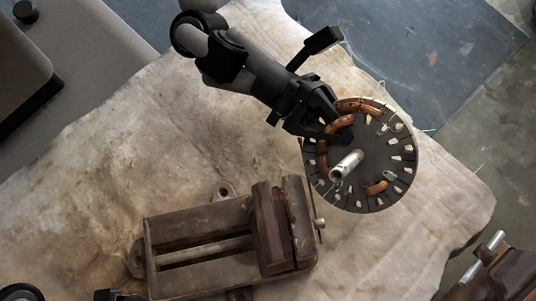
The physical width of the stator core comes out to 0.15 m.
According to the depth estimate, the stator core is 0.80 m from the camera.
